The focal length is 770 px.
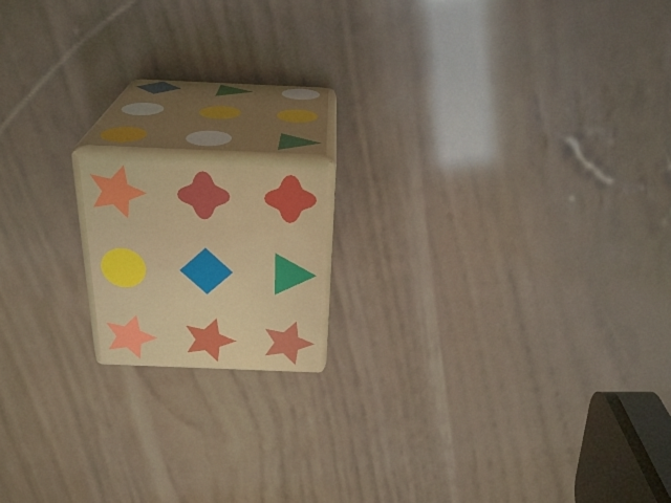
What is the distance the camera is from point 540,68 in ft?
0.704

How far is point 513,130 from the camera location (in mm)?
223

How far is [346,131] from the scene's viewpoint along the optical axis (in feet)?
0.732

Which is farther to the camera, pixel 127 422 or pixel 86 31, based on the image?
pixel 127 422

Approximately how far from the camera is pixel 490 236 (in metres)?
0.239

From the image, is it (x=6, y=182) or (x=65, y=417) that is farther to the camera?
(x=65, y=417)

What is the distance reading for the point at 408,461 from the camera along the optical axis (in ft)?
0.923

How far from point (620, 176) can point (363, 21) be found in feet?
0.292

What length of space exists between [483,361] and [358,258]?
5.8 centimetres

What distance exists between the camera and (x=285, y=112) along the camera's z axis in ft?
0.633

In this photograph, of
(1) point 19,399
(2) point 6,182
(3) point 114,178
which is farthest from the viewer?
(1) point 19,399

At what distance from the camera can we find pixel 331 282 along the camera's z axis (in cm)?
24.6

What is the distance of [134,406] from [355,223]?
0.104 meters

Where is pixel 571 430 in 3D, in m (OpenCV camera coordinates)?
(0.084, 0.063, 0.274)

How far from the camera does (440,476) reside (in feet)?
0.933

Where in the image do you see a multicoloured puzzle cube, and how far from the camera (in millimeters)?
(172, 167), 167 millimeters

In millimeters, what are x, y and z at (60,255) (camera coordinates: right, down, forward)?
(-86, 1, 242)
